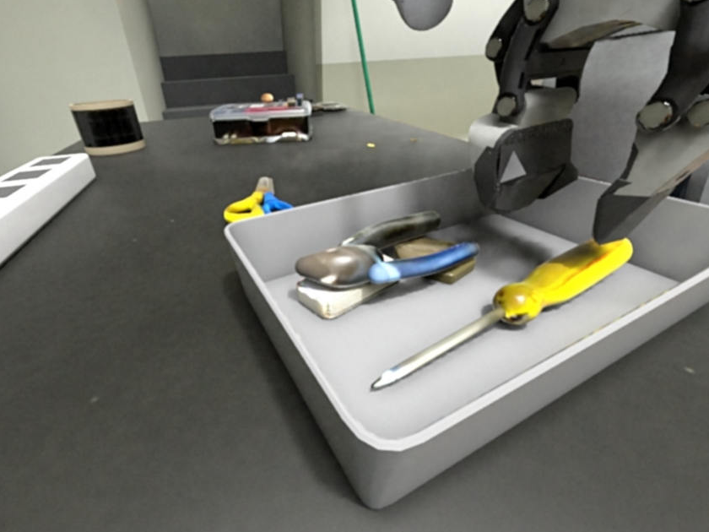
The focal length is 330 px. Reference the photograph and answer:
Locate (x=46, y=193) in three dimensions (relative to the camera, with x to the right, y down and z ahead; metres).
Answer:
(-0.272, -0.063, 0.238)

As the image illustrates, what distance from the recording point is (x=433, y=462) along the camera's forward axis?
0.292 ft

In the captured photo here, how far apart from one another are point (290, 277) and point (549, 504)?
13.5 centimetres

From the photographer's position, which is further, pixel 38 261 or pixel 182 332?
pixel 38 261

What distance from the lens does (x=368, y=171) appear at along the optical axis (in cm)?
37.3

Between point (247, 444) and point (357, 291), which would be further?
point (357, 291)

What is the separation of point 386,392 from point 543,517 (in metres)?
0.051

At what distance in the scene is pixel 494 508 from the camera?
0.100 meters

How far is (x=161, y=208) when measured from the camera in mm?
272

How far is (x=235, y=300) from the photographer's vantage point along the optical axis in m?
0.168

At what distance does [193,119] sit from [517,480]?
2.990ft

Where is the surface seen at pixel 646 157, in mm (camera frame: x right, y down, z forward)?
(98, -38, 135)

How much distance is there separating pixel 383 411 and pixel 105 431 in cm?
9.8

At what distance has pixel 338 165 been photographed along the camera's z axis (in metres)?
0.397

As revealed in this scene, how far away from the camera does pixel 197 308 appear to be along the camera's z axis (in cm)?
16.0

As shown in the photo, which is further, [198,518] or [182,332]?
[182,332]

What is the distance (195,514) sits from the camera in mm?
87
